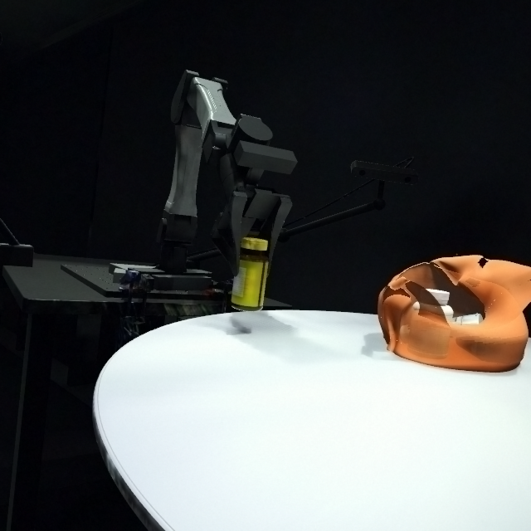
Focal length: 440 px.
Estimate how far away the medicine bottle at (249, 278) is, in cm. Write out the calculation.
True size ≈ 9.2 cm
Endpoints: (245, 311), (253, 249)
Size in the image = sqrt((253 - 245)^2 + (311 - 249)^2) = 63 px
Depth = focal length * true size / size in the image = 440 * 9.2 / 63 = 64.3 cm
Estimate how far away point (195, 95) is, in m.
0.894
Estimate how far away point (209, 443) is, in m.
0.321
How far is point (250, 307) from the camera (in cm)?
66.0
